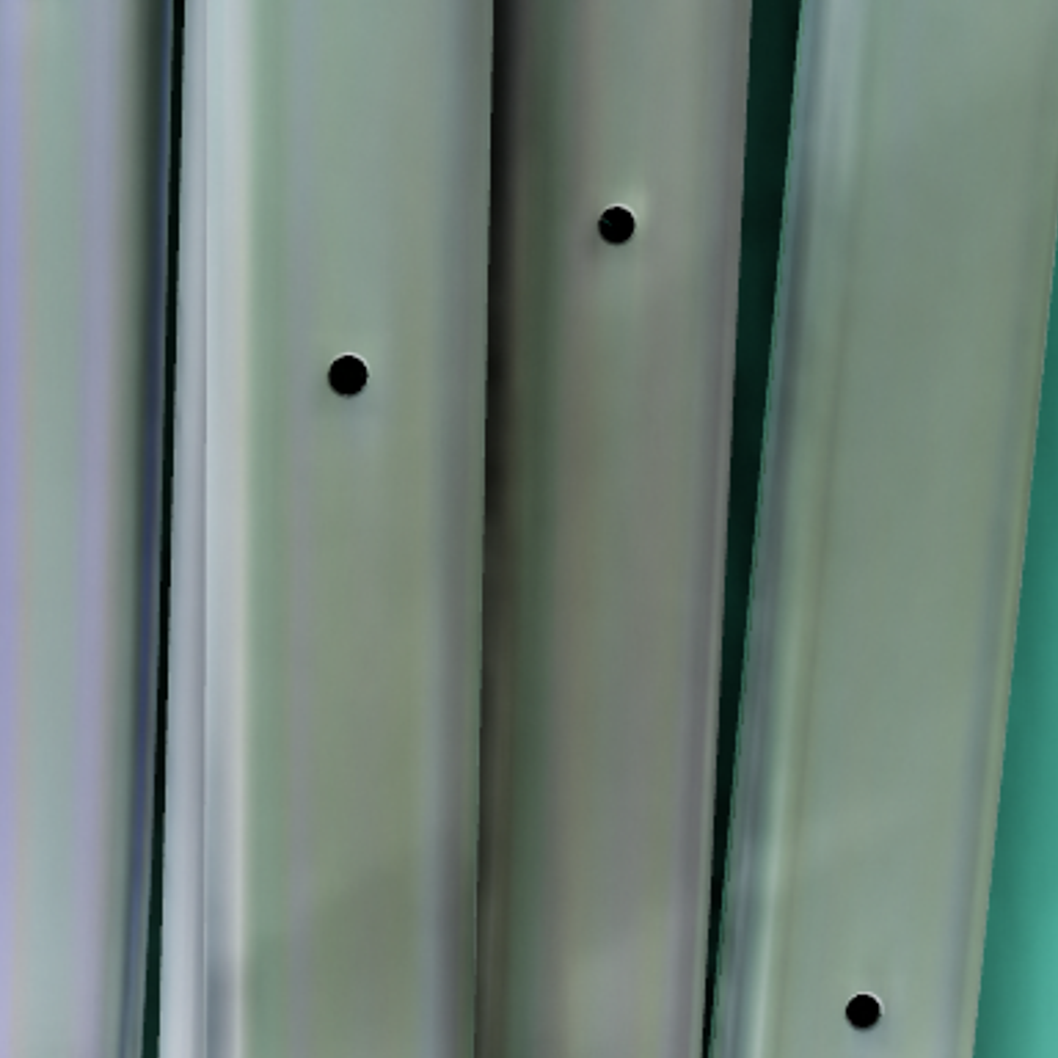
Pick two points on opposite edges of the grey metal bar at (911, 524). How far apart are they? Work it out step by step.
Real size ≈ 2.8 cm
Edges: (758, 509), (1024, 536)
Size in the image = √((1024 - 758)² + (536 - 509)²) = 267 px
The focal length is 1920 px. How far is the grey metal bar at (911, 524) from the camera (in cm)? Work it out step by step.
Distance from the camera = focal length · real size / size in the image = 1920 · 2.8 / 267 = 20.1 cm
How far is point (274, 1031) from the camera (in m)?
0.195
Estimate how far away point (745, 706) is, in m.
0.215
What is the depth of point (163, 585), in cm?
22.3
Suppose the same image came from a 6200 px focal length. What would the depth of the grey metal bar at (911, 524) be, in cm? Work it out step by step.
Distance from the camera = focal length · real size / size in the image = 6200 · 2.8 / 267 = 65.0 cm
